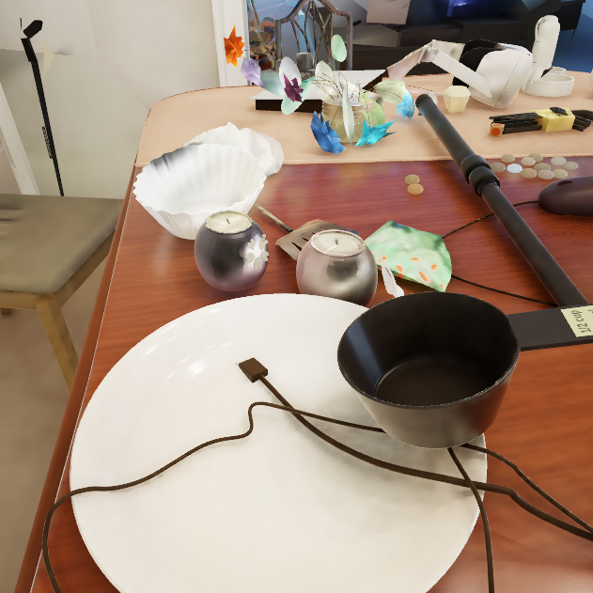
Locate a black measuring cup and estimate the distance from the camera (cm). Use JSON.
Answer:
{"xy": [447, 364], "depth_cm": 28.2}

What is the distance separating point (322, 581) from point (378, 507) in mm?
48

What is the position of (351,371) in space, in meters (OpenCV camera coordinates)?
(0.031, 0.042, 0.260)

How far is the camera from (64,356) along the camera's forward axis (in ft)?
3.737

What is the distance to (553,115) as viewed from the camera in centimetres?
75.7

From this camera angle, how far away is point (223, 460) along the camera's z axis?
0.877 ft

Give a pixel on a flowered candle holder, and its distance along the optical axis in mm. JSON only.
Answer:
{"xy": [231, 258], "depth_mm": 377}

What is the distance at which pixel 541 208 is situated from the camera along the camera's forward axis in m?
0.533

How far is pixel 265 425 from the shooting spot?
288 mm

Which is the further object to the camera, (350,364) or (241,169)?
(241,169)

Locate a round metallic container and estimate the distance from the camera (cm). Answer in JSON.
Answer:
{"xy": [338, 256], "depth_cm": 34.1}

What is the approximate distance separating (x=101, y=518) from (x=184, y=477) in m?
0.051

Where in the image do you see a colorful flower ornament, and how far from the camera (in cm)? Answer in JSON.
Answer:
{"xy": [355, 120], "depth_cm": 70.9}

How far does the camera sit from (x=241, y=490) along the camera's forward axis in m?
0.253

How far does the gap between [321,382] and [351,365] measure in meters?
0.057

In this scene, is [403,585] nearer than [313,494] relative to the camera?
Yes

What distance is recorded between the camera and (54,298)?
3.491ft

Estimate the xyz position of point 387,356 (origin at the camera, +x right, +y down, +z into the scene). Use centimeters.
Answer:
(5.5, 3.7, 28.8)

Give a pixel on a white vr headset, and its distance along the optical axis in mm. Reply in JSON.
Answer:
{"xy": [504, 64], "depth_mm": 818}

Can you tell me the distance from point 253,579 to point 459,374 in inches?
6.01

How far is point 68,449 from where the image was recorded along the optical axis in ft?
0.938

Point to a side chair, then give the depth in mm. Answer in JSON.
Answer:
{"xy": [65, 233], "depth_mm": 1226}

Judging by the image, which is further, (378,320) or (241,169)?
(241,169)
